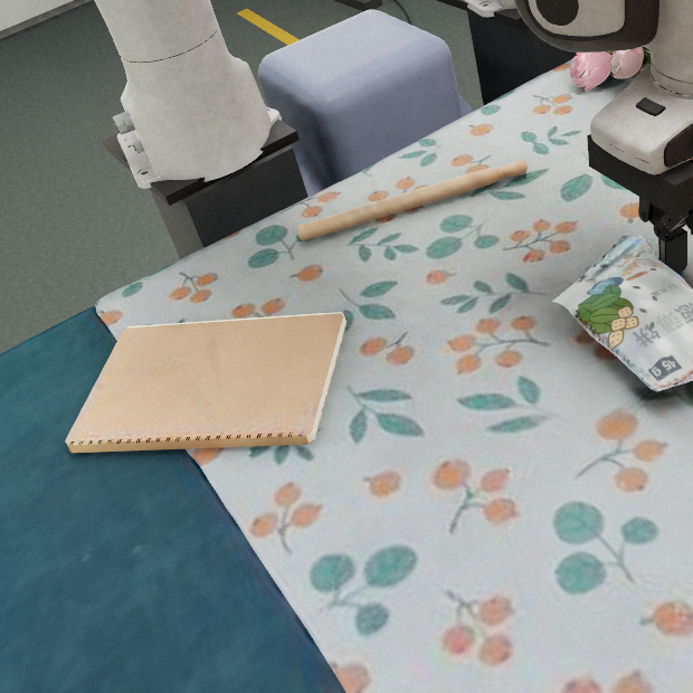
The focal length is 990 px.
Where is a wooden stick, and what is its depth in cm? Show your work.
Pixel: (487, 177)
Endpoints: (297, 234), (527, 164)
Span in the image = sqrt((527 - 297)^2 + (234 - 164)^2) = 240 px
Actual span ≈ 23.6 cm
Distance = focal length * actual span / span in the image = 990 * 23.6 / 240 = 97.3 cm
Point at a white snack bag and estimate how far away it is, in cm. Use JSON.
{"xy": [653, 334], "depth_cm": 72.3}
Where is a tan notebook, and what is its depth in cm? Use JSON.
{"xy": [264, 396], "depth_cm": 79.0}
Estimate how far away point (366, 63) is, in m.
1.240
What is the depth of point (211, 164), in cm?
109.2
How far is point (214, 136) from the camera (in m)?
1.080
